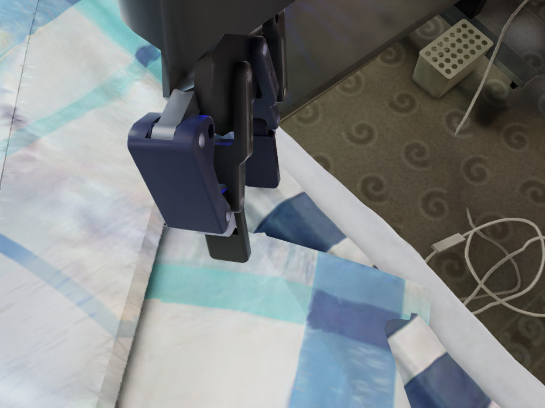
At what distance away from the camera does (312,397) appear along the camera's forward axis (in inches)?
12.32

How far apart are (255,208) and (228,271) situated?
0.050 meters

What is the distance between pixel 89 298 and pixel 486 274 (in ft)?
4.515

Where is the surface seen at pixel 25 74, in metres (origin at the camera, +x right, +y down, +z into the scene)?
(-0.152, -0.080, 0.360)

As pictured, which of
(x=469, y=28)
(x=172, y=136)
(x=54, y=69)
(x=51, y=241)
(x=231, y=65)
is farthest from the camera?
(x=469, y=28)

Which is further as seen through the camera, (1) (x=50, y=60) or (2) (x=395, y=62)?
(2) (x=395, y=62)

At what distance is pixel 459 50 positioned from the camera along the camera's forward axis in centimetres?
179.3

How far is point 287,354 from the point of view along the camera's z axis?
1.054 ft

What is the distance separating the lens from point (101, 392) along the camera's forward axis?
302 millimetres

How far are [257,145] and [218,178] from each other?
0.068 meters

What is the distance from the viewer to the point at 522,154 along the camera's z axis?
65.91 inches

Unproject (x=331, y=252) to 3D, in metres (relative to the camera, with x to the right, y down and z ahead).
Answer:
(0.036, 0.030, 0.360)

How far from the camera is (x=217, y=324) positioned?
12.92 inches

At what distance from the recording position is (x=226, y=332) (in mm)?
326

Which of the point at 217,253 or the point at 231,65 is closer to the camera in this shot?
the point at 231,65

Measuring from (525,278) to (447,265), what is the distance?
0.203 meters

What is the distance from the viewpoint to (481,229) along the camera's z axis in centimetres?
157.8
